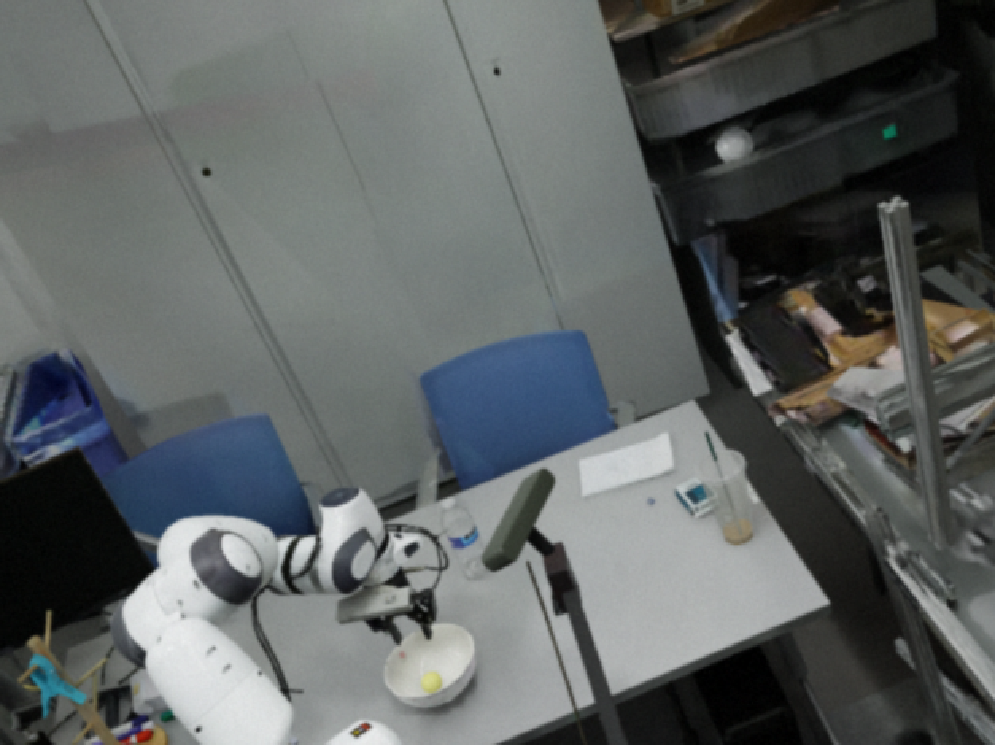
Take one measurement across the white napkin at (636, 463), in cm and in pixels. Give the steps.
Real size ~ 21.3 cm
Endpoints: (582, 480), (672, 452)
Size in pixels = sqrt((672 - 582)**2 + (480 - 452)**2) = 94 px
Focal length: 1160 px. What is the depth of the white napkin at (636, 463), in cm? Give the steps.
Depth = focal length * real size / size in pixels = 1160 * 21.3 / 94 = 262.9 cm
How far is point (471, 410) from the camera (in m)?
2.960
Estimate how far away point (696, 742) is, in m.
2.813
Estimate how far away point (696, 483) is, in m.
2.466
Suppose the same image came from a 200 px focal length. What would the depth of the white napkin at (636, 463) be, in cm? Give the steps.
Depth = focal length * real size / size in pixels = 200 * 21.3 / 94 = 45.3 cm
